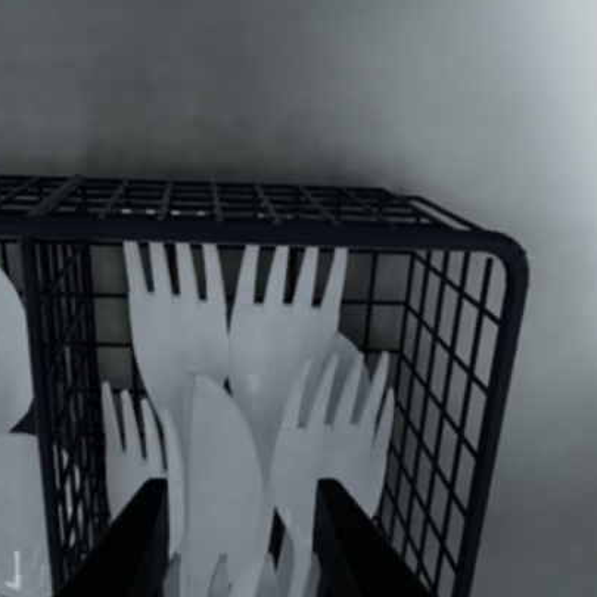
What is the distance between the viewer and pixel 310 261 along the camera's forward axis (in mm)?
161

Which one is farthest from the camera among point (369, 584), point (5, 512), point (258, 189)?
point (5, 512)

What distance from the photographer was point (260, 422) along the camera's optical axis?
0.181 m

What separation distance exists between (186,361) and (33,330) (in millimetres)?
60

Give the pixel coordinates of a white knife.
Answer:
(218, 454)

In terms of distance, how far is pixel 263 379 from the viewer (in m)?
0.178

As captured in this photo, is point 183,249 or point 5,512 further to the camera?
point 5,512

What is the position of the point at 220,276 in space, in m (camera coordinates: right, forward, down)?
(-0.018, 0.161, -0.005)

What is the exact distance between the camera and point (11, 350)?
16.3 centimetres

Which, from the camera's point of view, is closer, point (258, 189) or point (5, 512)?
point (258, 189)

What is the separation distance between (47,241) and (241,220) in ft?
0.211

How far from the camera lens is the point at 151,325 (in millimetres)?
175

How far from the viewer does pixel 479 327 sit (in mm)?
140

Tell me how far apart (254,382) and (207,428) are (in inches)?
0.65

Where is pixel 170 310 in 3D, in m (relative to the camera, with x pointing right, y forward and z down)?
(-0.032, 0.172, 0.003)

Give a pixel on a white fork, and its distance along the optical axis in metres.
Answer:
(347, 457), 0.189 metres

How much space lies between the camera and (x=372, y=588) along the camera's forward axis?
74 mm

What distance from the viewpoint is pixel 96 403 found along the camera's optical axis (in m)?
0.187

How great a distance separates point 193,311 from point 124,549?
0.305ft
